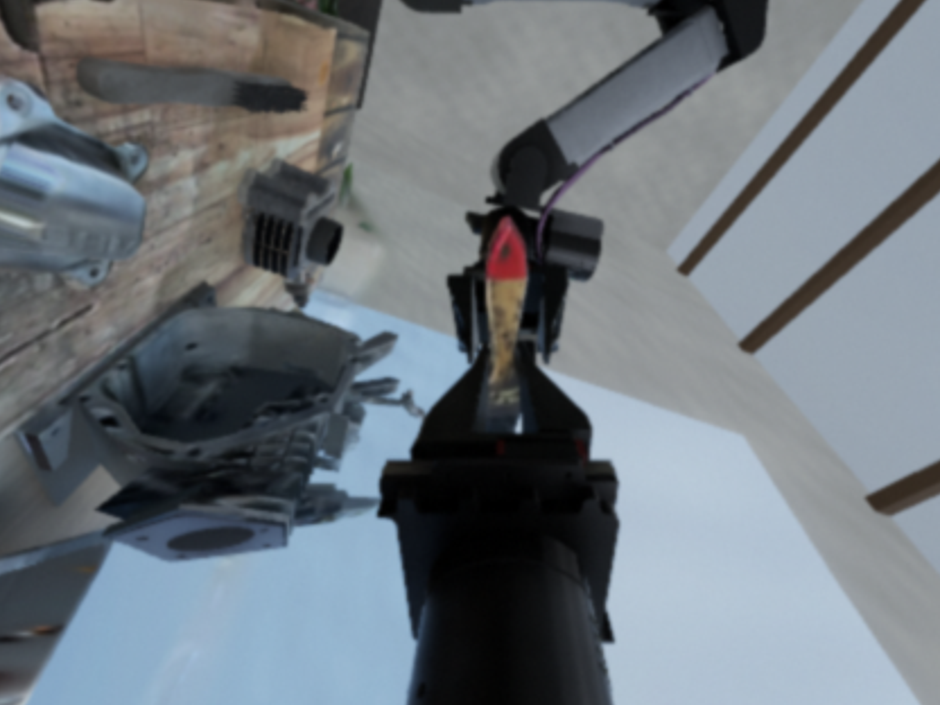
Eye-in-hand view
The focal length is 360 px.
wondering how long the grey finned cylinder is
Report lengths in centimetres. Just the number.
14.2
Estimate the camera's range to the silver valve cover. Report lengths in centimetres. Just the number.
18.8
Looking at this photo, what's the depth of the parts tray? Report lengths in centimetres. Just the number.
27.7
